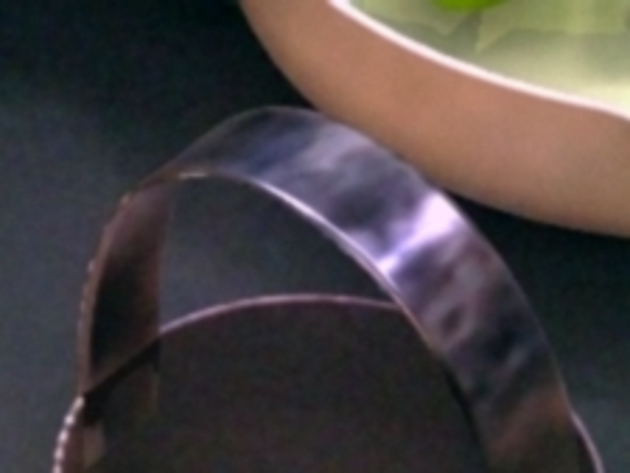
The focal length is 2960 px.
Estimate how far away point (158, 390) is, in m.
0.309
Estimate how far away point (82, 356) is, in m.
0.293
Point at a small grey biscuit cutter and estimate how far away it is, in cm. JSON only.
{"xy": [387, 398], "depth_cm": 31.7}
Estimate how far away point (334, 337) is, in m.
0.313
